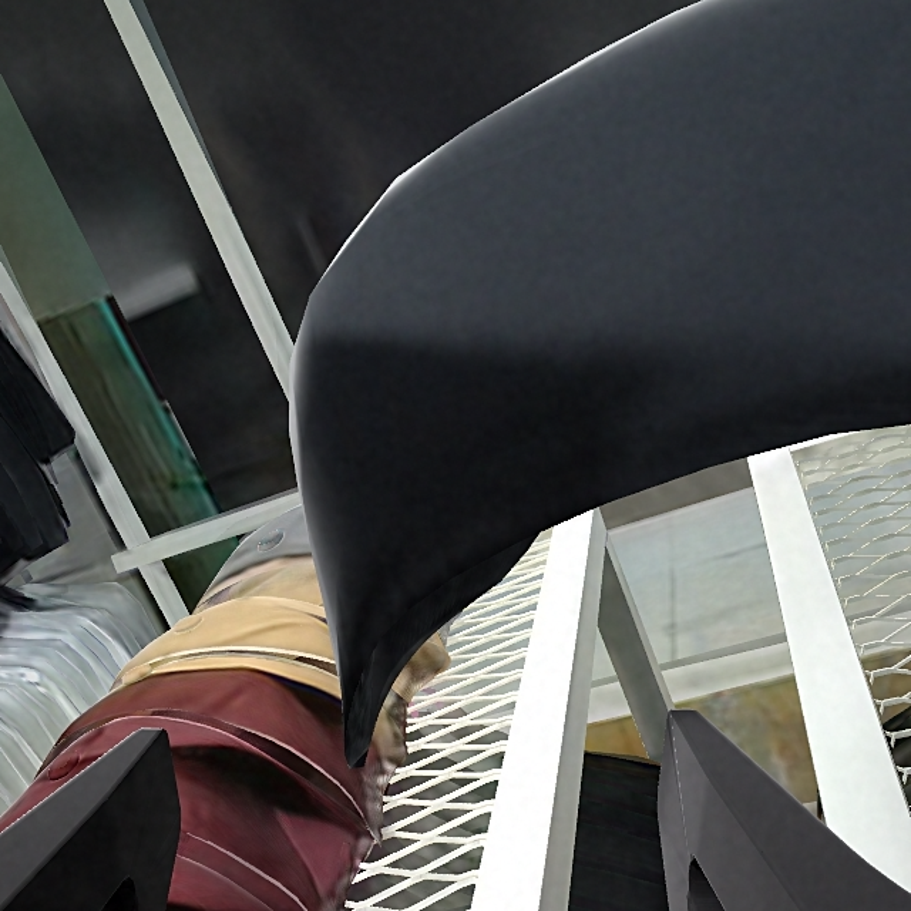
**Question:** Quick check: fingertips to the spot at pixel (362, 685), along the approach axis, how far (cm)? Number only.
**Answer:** 1.6

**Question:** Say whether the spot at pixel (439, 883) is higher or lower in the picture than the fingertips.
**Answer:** lower

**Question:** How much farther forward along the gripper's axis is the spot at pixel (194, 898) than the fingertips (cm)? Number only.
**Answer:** 19.5

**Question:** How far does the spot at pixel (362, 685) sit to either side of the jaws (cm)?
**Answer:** 0.7 left

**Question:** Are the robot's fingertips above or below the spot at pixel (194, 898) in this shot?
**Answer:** above

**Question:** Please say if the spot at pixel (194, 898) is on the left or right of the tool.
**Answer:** left

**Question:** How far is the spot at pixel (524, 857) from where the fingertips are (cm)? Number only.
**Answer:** 39.1

